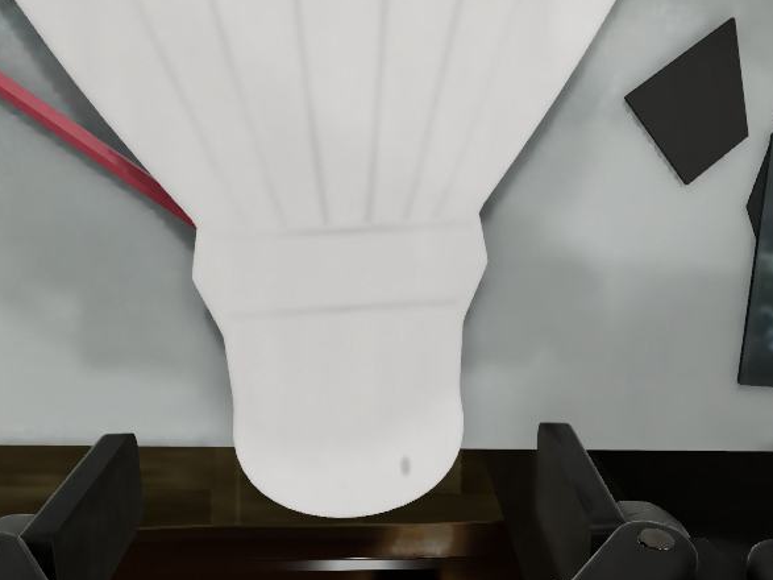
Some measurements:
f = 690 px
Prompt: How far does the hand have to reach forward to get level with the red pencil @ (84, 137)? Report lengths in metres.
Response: 0.058

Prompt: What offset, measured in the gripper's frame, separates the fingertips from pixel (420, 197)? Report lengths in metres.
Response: 0.021 right, 0.051 up, 0.048 forward

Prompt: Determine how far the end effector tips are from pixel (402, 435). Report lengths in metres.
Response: 0.050

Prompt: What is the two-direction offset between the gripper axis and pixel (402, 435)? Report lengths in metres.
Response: 0.015 right, 0.021 down

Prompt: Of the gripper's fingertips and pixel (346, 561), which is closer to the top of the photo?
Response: the gripper's fingertips

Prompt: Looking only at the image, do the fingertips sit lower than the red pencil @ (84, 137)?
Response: yes

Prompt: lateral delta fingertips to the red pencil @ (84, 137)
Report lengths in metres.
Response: 0.079 left

